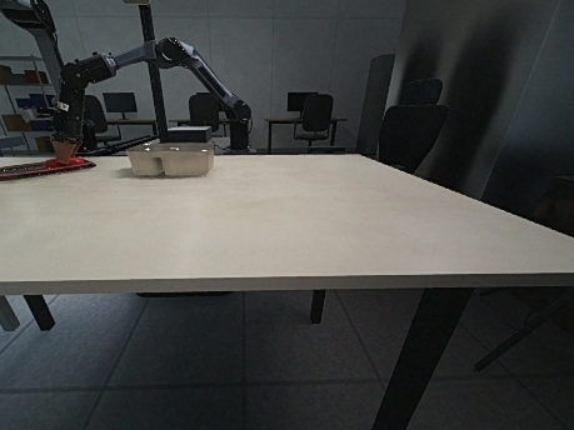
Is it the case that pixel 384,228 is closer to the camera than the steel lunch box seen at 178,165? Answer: yes
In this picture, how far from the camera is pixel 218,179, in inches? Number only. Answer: 22.3
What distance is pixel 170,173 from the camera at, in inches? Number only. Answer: 22.2
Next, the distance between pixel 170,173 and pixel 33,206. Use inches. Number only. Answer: 10.8
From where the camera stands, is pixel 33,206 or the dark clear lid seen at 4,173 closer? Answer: pixel 33,206
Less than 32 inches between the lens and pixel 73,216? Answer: yes
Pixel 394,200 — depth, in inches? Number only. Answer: 19.1
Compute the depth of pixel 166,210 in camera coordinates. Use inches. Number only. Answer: 14.9
